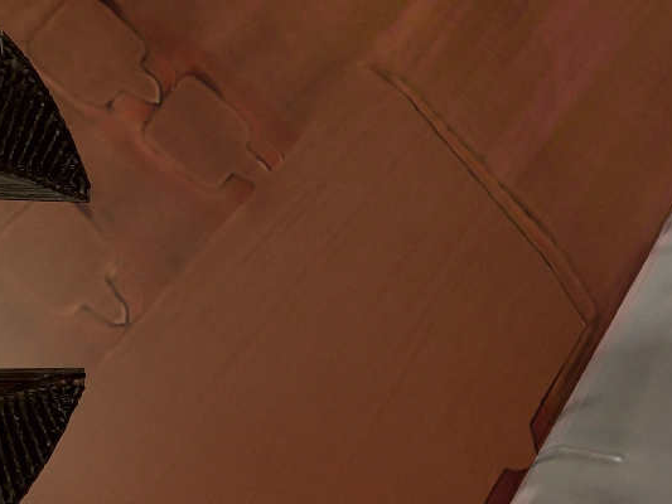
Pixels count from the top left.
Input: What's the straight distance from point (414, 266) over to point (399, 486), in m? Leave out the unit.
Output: 0.108
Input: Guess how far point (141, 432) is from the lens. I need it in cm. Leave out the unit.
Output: 33.2
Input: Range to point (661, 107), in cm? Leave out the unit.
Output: 55.9
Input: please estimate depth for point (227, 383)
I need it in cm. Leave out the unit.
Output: 35.6
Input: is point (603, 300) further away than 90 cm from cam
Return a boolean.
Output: false
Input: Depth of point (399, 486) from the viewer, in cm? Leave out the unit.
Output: 41.2
